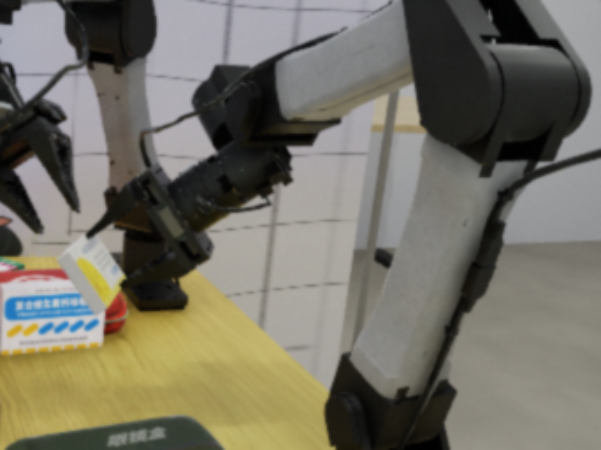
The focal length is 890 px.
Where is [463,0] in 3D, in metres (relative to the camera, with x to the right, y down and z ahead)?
(0.102, -0.141, 0.572)

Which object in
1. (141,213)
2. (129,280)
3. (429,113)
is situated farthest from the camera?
(141,213)

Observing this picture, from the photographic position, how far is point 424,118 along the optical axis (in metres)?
0.586

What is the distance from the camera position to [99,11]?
1.005 meters

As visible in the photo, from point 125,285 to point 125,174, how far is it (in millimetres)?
313

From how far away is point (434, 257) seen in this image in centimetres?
61.7

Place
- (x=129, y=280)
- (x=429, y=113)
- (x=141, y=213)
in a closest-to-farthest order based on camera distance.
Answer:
(x=429, y=113)
(x=129, y=280)
(x=141, y=213)

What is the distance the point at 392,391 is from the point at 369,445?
1.89 inches

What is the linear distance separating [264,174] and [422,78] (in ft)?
0.863

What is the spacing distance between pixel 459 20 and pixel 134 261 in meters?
0.742

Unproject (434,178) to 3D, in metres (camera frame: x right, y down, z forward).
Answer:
(0.089, -0.031, 0.604)

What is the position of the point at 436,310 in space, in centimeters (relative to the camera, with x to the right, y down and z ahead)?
(9.4, 5.9, 63.1)

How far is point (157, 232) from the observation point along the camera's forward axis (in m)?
1.186

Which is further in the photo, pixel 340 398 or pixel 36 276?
pixel 36 276

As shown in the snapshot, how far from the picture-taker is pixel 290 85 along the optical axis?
0.734m

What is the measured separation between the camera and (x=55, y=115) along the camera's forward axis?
79.8 centimetres

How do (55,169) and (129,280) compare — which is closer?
(55,169)

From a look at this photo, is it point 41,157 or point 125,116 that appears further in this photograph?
point 125,116

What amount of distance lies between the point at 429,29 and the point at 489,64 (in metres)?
0.054

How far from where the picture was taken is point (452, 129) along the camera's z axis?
566mm

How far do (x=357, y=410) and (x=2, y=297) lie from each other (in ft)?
1.549

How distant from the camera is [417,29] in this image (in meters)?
0.586

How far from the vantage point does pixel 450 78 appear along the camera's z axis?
56.4cm
